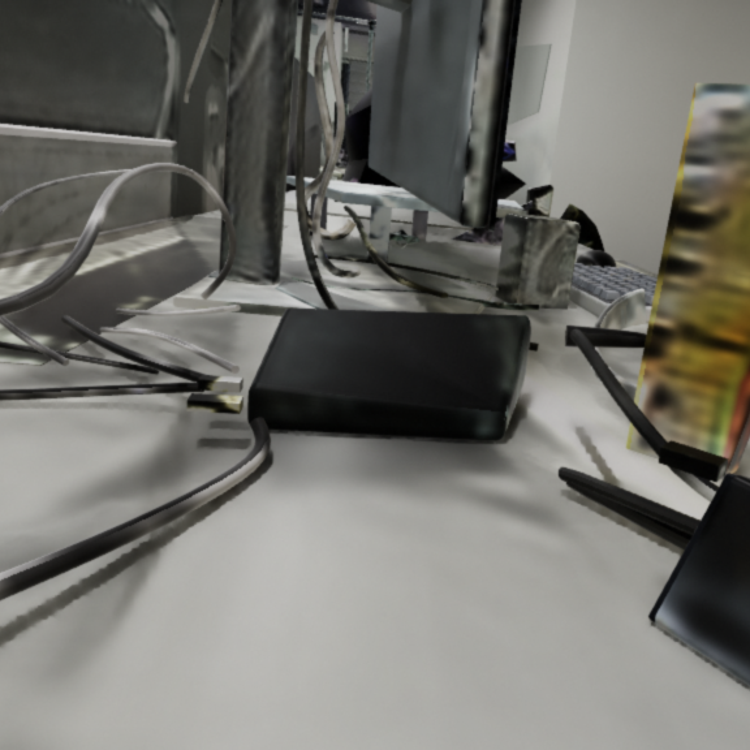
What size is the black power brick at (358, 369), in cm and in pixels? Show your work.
Actual size ~ 12.7 cm
Endpoints: (260, 365), (524, 378)
Size in the image = sqrt((524 - 260)**2 + (378 - 365)**2) = 264 px
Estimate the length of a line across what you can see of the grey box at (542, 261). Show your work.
Actual size ~ 7.8 cm
Endpoints: (500, 256), (574, 266)
Size in the image = sqrt((574 - 500)**2 + (266 - 256)**2) = 75 px
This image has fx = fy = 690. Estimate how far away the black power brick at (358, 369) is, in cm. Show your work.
Depth = focal length * actual size / size in the image = 690 * 12.7 / 264 = 33.2 cm
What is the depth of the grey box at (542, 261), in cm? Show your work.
Depth = focal length * actual size / size in the image = 690 * 7.8 / 75 = 71.8 cm
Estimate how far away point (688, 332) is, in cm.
31.8
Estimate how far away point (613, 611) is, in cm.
20.7
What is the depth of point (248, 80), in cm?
55.8
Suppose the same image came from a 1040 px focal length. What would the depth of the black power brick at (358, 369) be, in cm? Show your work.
Depth = focal length * actual size / size in the image = 1040 * 12.7 / 264 = 50.0 cm
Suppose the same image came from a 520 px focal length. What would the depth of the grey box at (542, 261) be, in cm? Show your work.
Depth = focal length * actual size / size in the image = 520 * 7.8 / 75 = 54.1 cm
